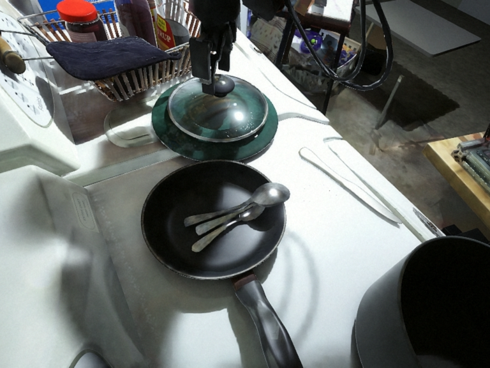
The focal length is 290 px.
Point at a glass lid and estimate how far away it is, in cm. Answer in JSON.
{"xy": [194, 108], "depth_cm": 51.8}
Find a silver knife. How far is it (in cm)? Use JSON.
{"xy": [313, 160], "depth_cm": 54.8}
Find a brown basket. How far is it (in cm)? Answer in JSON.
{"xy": [13, 65], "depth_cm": 43.7}
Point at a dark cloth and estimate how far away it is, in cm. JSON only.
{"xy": [97, 68], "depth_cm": 46.6}
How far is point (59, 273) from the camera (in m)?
0.302
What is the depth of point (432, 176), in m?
1.889
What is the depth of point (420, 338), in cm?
37.6
